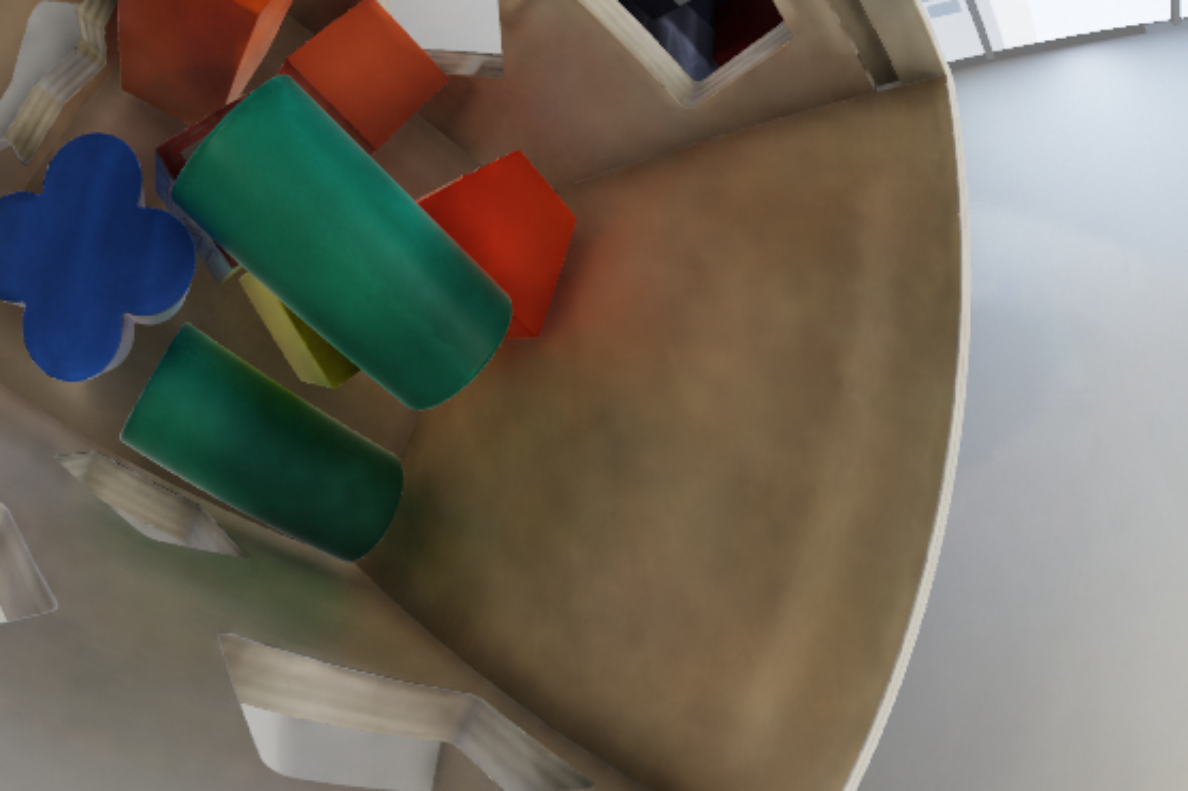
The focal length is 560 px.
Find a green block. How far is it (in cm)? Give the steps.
Location: (397, 293)
Edge pixels: (288, 308), (405, 192)
Size in the image = sqrt((405 - 288)^2 + (308 - 192)^2) = 165 px
Physical size ≈ 2.8 cm
Depth = focal length * physical size / size in the image = 560 * 2.8 / 165 = 9.5 cm
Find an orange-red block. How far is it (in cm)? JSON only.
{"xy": [178, 26], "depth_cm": 7.8}
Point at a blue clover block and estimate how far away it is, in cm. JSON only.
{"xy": [37, 248], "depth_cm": 6.8}
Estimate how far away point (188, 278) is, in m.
0.085
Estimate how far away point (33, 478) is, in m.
0.058
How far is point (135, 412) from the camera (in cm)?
8.8
